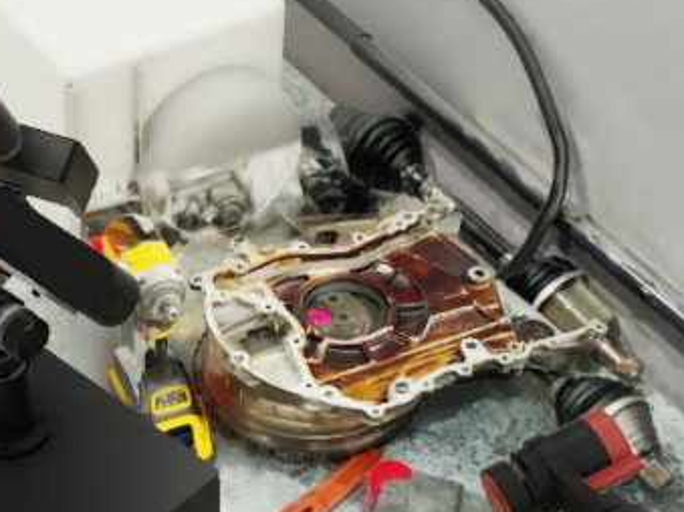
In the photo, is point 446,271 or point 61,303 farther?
point 446,271

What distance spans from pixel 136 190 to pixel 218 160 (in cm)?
11.5

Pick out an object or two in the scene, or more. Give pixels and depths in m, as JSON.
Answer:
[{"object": "wall pipe", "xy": [515, 182], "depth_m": 2.219}, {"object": "stained metal housing", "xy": [263, 289], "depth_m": 2.064}]

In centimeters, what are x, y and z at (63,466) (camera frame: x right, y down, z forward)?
(-20.4, 15.5, 133.5)

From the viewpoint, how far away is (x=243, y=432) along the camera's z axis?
2.045 meters

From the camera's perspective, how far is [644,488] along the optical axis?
2.075 meters

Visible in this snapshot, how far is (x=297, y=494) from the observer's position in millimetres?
2033

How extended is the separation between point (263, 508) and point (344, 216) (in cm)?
42.8

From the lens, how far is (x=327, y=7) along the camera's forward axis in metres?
2.463

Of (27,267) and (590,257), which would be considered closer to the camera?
(27,267)

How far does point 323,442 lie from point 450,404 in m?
0.193

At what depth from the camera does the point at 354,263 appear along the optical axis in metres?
2.136

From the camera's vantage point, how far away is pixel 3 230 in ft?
4.208

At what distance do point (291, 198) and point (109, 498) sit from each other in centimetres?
103.3

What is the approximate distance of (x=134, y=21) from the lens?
7.158ft

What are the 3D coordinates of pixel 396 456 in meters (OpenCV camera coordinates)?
(0.062, 0.228, 2.086)

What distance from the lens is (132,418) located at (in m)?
1.376
